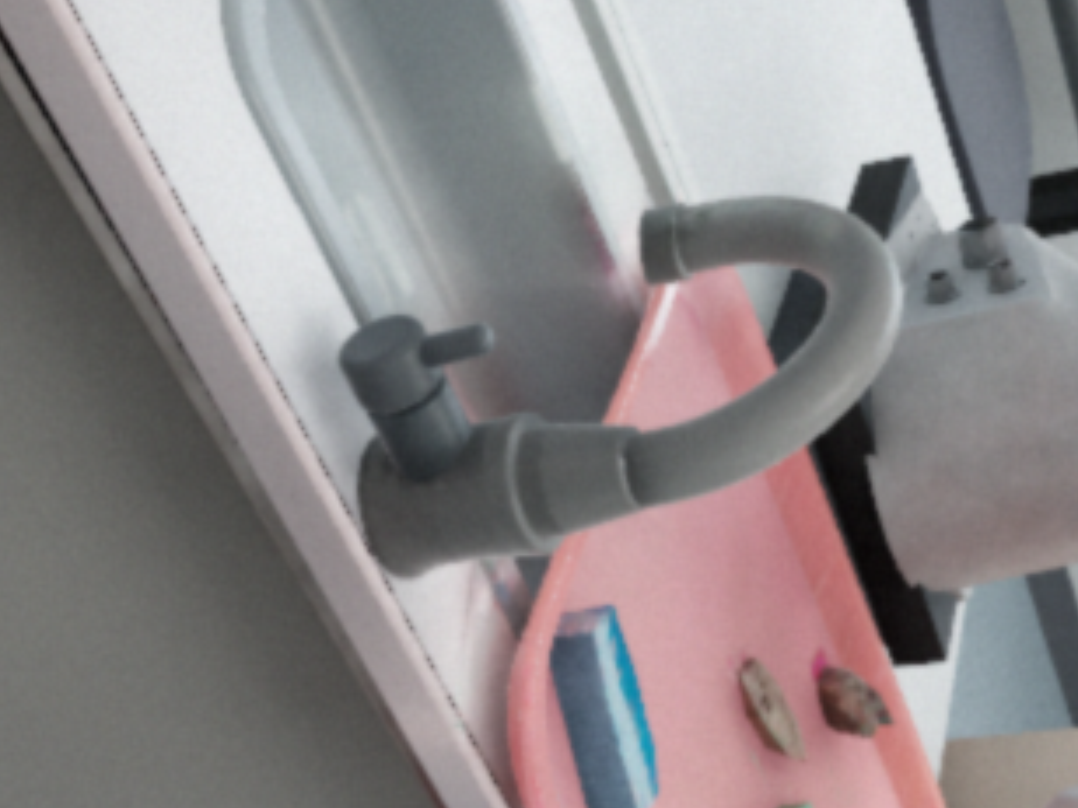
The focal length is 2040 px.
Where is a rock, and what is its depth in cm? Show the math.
Pixel: (841, 690)
Edge pixels: (827, 664), (868, 737)
Size in the image = sqrt((868 - 827)**2 + (737 - 664)**2) = 84 px
Real size ~ 3.7 cm
Depth = focal length * real size / size in the image = 2040 * 3.7 / 84 = 89.9 cm
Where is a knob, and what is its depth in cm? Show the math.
Pixel: (376, 351)
Edge pixels: (399, 315), (435, 388)
Size in the image = sqrt((435 - 399)**2 + (388 - 315)**2) = 81 px
Real size ~ 2.3 cm
Depth = focal length * real size / size in the image = 2040 * 2.3 / 81 = 57.9 cm
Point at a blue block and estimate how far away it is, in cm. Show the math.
Pixel: (589, 676)
Edge pixels: (563, 725), (643, 704)
Size in the image = sqrt((643 - 563)**2 + (725 - 704)**2) = 83 px
Real size ~ 2.7 cm
Depth = focal length * real size / size in the image = 2040 * 2.7 / 83 = 66.4 cm
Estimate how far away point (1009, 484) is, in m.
0.909
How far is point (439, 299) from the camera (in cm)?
75.9
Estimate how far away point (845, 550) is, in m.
0.913
